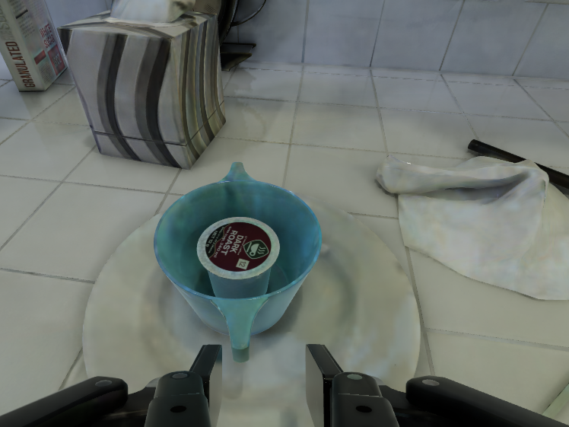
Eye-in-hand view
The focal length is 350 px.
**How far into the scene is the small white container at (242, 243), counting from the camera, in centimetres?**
The depth is 21.5 centimetres.

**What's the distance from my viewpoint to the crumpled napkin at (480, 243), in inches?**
Depth: 12.0 inches.

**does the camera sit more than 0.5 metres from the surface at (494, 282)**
No.

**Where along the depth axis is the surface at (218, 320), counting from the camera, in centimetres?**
It's 19.9 centimetres away.

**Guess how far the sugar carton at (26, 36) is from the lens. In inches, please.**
It's roughly 17.7 inches from the lens.

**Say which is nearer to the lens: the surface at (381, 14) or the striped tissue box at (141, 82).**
Should be the striped tissue box at (141, 82).

